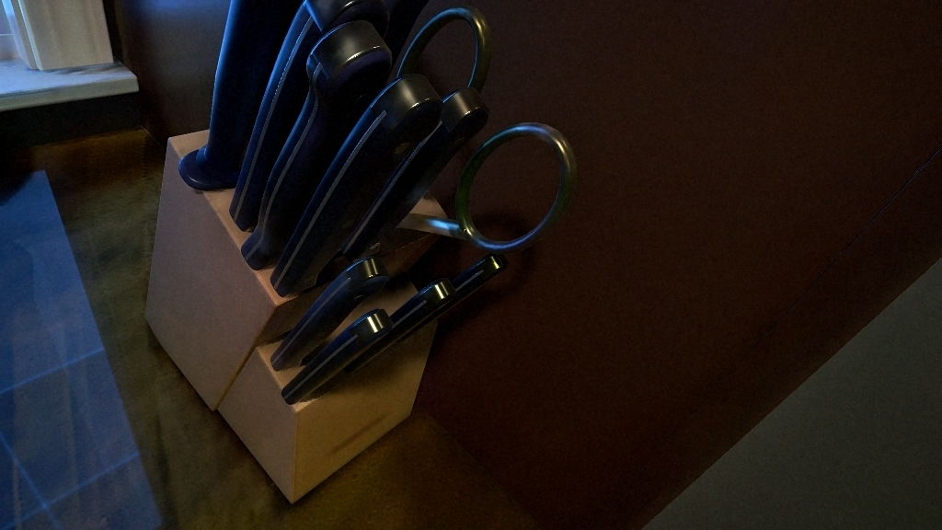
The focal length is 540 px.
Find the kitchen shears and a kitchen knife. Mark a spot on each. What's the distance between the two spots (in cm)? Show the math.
Kitchen shears: pixel (557, 211), depth ≈ 19.8 cm
Kitchen knife: pixel (390, 123), depth ≈ 14.3 cm
Gap in the image plane ≈ 5.6 cm
Depth gap = 19.8 − 14.3 = 5.5 cm
Total distance = √(gap in the image plane² + depth gap²) = √(5.6² + 5.5²) = 7.8 cm
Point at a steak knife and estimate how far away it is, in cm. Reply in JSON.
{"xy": [364, 339], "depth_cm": 19.4}
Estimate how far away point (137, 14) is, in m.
0.496
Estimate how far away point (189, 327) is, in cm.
32.8
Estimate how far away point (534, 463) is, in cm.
35.2
